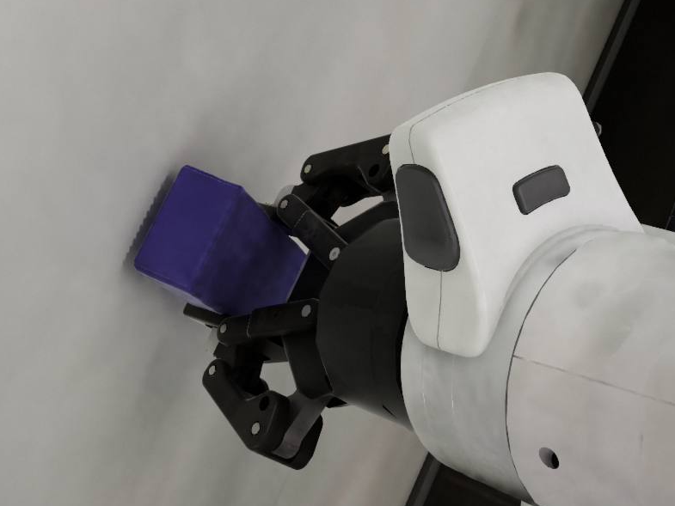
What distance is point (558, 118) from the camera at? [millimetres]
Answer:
307 mm
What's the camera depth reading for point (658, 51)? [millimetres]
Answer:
1703 mm
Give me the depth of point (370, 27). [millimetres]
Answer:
583 mm
